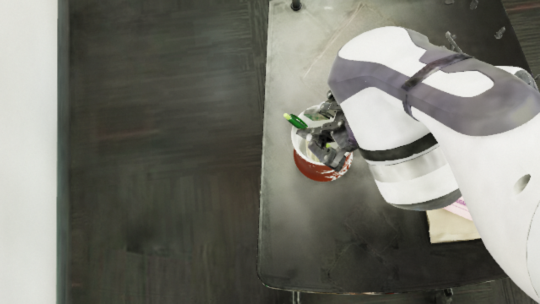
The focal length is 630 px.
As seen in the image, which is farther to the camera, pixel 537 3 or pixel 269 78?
pixel 537 3

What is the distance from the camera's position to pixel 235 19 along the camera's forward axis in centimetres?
219.7

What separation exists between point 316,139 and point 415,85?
37.4 cm

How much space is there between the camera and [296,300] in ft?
5.880

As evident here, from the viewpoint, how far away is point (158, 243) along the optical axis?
197.1 centimetres

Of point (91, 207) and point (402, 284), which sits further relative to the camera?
point (91, 207)

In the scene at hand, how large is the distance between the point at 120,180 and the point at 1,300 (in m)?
0.633

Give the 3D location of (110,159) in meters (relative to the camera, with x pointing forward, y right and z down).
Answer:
(2.065, -0.518, 0.023)

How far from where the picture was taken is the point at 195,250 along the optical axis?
6.424 ft

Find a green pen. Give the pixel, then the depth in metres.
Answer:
(292, 119), 0.896 metres

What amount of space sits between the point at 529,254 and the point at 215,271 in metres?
1.631

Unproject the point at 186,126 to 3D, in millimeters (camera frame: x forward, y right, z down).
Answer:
(2086, -276, -85)

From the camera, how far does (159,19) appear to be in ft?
7.260

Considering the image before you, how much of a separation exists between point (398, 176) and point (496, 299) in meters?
1.446

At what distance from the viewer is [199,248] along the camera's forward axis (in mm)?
1959

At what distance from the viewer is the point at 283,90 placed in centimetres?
103.7

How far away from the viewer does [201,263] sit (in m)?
1.945

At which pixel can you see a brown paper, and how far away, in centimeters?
[455,223], 94.6 centimeters

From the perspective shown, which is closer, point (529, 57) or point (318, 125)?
point (318, 125)
